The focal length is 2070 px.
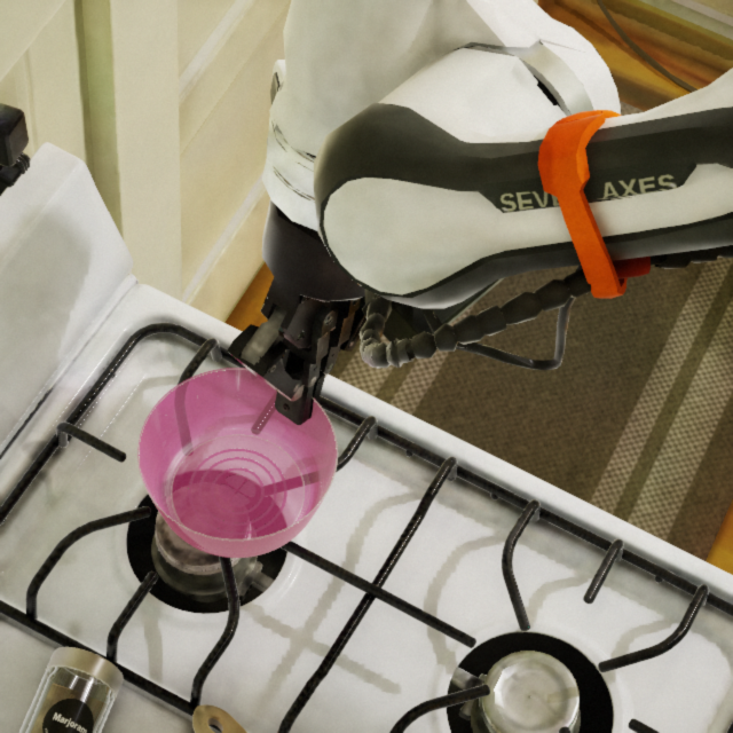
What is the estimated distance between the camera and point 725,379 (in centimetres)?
244.9

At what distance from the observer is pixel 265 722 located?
124.6 centimetres

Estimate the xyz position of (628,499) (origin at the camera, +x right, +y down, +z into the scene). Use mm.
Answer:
(298, 152, 2355)

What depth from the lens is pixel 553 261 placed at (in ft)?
3.048

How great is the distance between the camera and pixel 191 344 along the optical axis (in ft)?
4.481

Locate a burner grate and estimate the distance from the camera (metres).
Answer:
(701, 593), 1.246 metres

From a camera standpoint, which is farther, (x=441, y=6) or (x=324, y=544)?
(x=324, y=544)

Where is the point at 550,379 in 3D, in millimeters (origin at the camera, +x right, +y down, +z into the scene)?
(216, 15, 2431)

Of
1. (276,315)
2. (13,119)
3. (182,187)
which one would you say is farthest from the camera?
(182,187)

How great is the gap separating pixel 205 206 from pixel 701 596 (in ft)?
3.554

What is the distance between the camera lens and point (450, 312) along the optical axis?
108.9 centimetres

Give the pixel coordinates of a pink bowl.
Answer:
[172, 444]

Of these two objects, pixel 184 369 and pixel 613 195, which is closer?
pixel 613 195

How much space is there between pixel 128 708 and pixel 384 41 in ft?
1.443

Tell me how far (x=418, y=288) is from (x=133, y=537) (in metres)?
0.464

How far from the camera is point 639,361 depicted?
2.453 m

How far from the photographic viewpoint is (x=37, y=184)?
1291mm

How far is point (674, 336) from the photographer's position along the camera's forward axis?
247.6 centimetres

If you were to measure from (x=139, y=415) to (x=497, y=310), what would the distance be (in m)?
0.482
